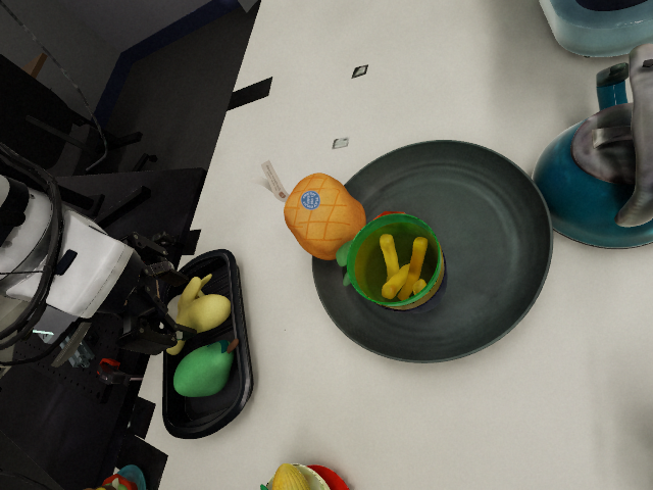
Using depth, how far is the orange plush pineapple at x=320, y=226 from the yellow toy fry at x=419, y=257?
about 106 millimetres

Can you measure the dark blue cup at x=424, y=306 to the green plush pear at x=204, y=381?
about 294 millimetres

Depth-wise, the yellow plush banana at x=194, y=300 or the yellow toy fry at x=419, y=257: which comes first?
the yellow toy fry

Hey, which is nearer the camera, the dark blue cup at x=424, y=306 or the spot at pixel x=32, y=117?
the dark blue cup at x=424, y=306

Distance between the yellow plush banana at x=194, y=300 and the spot at pixel x=36, y=268 please
about 213 millimetres

For this image, determine the depth of the orange plush pineapple at x=320, y=226.
about 338 millimetres

